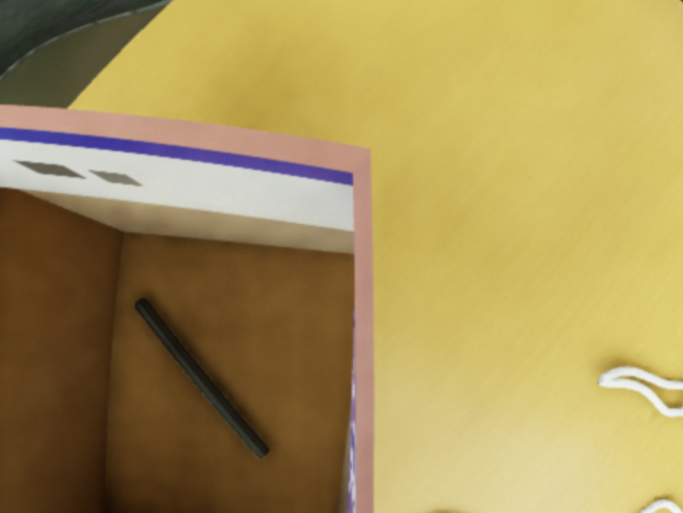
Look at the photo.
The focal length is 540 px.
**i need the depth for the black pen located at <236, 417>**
Roughly 0.308 meters.

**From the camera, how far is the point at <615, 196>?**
Roughly 0.344 meters.

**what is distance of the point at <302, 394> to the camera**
Roughly 0.320 meters.

